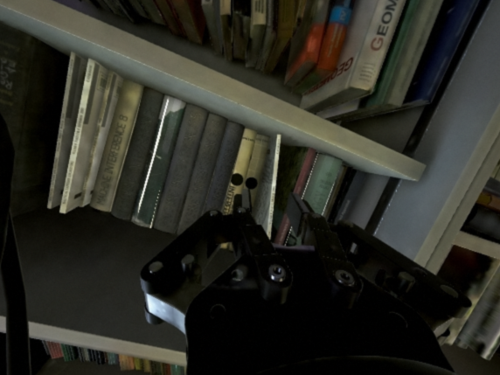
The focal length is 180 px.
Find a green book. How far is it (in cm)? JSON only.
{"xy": [329, 167], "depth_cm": 30.1}
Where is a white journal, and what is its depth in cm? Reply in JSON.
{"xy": [99, 78], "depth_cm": 28.4}
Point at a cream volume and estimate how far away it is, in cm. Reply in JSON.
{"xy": [119, 137], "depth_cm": 33.3}
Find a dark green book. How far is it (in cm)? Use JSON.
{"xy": [154, 183], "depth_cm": 34.5}
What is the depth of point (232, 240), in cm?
12.2
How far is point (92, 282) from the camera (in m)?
0.32
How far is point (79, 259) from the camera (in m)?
0.36
